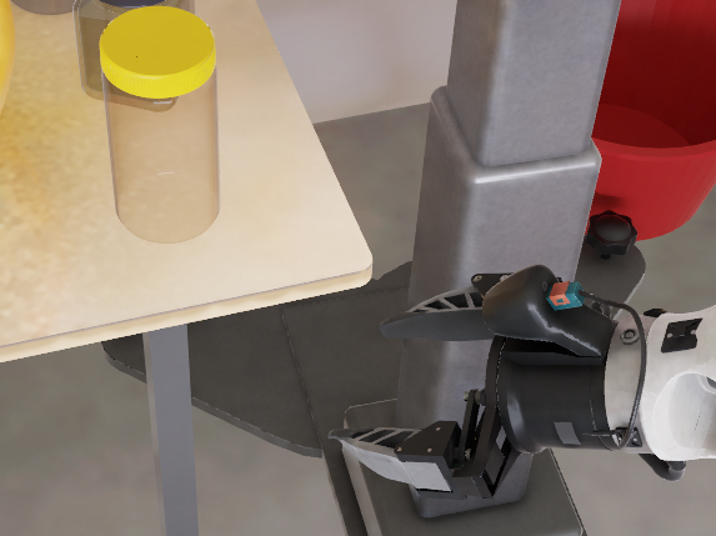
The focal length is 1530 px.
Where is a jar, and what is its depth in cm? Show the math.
Position in the image: (180, 179)
Endpoints: (110, 156), (218, 153)
Span in the image = sqrt((218 - 110)**2 + (156 - 153)**2) = 108 px
Actual span ~ 7.2 cm
Distance = focal length * actual span / span in the image = 1530 * 7.2 / 108 = 102.0 cm
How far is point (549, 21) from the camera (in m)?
1.13
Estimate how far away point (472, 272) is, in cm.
131.1
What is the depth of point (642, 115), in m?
2.24
